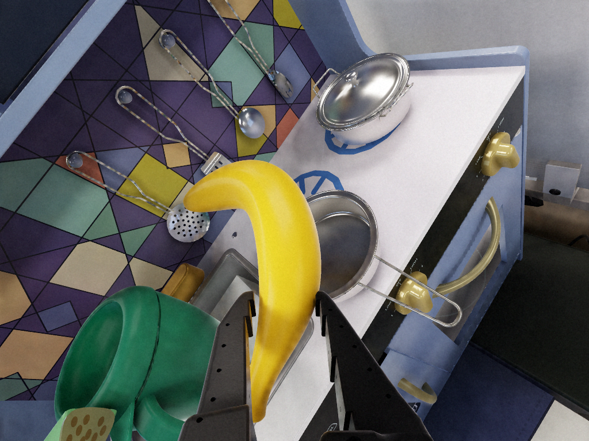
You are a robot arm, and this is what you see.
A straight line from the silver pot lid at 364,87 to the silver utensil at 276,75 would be five inches long.
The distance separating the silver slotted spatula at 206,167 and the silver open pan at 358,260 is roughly eight inches.
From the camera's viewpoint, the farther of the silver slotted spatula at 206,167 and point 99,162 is the silver slotted spatula at 206,167.
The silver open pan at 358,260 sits nine inches from the camera.
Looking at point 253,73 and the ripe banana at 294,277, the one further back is point 253,73.
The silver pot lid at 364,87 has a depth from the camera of eleven inches.
